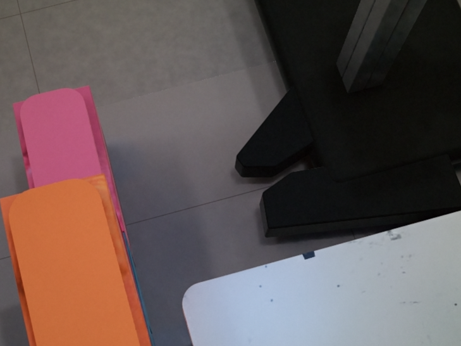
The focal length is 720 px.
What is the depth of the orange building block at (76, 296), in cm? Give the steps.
Physical span: about 15.3 cm
Endpoints: (22, 311), (133, 282)
Span in pixels = sqrt((133 - 22)^2 + (311 - 282)^2) = 115 px
Distance from the camera = focal length * physical span / span in pixels = 720 * 15.3 / 115 = 95.8 cm
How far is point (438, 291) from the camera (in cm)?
100.8
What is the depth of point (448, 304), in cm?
100.2
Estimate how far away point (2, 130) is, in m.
1.69
